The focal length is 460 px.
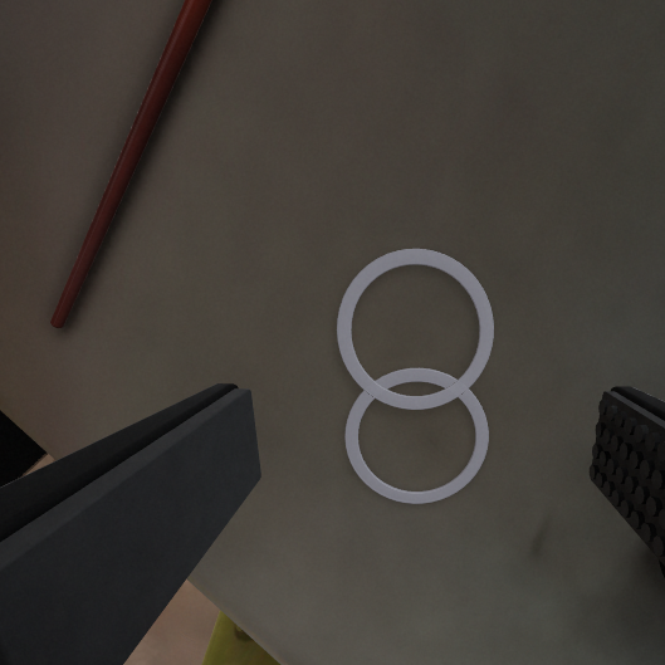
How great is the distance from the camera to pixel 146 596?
5.5cm

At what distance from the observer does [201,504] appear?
2.84 inches

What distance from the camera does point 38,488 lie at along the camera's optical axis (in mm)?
52

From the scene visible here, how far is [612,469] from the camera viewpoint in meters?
0.074

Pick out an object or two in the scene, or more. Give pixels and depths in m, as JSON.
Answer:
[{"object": "white ring", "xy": [477, 293], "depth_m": 0.168}]

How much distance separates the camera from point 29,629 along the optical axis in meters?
0.040

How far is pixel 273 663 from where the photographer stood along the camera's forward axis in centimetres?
47.9

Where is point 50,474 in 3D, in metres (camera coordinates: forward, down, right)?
(0.056, 0.019, -0.030)

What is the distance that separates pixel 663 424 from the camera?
0.062m

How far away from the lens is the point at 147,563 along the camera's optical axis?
57 millimetres
